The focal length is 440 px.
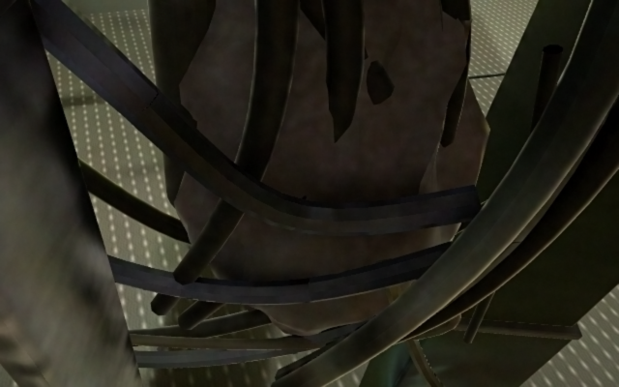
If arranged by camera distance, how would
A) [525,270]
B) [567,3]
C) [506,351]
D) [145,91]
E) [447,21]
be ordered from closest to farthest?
1. [145,91]
2. [447,21]
3. [567,3]
4. [525,270]
5. [506,351]

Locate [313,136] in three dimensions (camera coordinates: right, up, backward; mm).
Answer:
(1, 11, -90)

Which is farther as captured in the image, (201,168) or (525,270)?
(525,270)

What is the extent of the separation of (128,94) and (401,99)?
2.12 inches

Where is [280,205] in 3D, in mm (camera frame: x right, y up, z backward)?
(-5, -2, -85)

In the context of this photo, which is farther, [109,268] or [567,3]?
[567,3]

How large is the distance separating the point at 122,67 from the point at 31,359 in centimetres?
3.8

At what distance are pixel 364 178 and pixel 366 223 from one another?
0.043 ft

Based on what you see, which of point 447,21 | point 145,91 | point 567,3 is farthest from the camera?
point 567,3

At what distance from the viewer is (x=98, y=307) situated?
67 mm

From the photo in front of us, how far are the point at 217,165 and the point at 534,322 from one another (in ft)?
0.681

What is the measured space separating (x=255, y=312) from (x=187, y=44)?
9.7 centimetres

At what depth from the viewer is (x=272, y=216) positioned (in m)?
0.084

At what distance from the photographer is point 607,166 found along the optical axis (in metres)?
0.078

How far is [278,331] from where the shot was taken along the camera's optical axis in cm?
71.3

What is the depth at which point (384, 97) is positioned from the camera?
87mm

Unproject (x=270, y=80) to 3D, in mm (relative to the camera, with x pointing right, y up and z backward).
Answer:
(-6, 19, -73)

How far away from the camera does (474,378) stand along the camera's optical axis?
269 mm

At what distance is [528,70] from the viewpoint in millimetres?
152

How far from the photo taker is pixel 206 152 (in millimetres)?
74

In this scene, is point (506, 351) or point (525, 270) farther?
point (506, 351)

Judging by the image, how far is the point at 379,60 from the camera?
85 millimetres

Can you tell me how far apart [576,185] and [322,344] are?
0.317 feet
